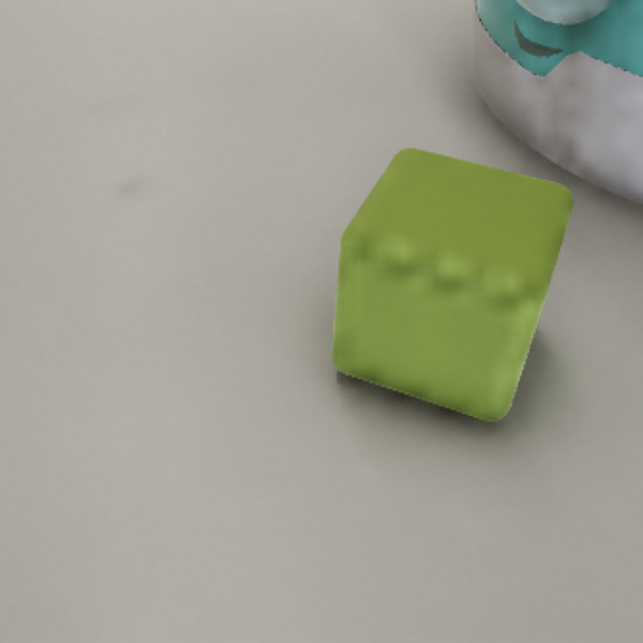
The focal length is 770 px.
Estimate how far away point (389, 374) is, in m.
0.109
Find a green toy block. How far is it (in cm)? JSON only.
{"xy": [470, 260], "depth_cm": 9.4}
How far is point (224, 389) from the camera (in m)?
0.112
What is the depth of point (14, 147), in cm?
16.0
